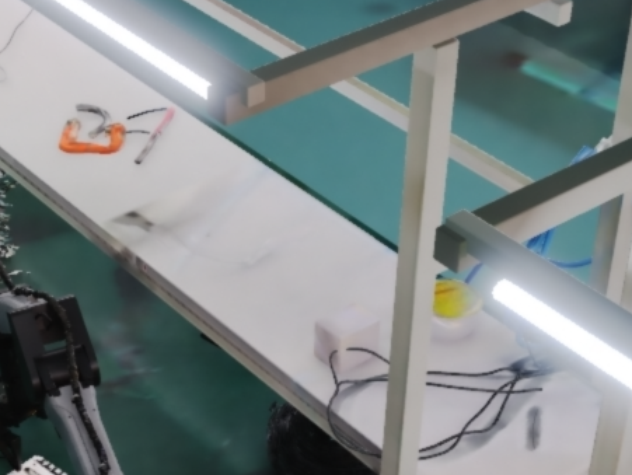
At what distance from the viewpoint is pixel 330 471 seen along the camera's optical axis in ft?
7.44

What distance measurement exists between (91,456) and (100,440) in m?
0.02

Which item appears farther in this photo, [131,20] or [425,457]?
[425,457]

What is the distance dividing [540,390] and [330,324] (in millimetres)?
267

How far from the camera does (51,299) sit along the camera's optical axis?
203.1cm

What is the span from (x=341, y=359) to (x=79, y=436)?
0.34 metres

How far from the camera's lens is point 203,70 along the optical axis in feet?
4.52

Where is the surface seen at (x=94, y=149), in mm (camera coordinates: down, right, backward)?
(-134, -335, -2370)

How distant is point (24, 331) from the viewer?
78.89 inches

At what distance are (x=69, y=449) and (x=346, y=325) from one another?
1.265 ft

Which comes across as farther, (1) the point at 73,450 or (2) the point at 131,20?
(1) the point at 73,450

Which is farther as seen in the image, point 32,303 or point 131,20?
point 32,303

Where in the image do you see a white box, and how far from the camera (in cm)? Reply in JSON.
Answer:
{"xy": [338, 331], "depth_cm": 193.8}

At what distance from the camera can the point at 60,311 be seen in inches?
79.51

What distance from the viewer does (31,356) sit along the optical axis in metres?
1.99

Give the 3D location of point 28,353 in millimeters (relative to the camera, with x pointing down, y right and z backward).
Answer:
(149, -368, -1994)

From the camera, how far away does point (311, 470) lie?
227.9 cm

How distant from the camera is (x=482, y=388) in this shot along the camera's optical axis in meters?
1.90
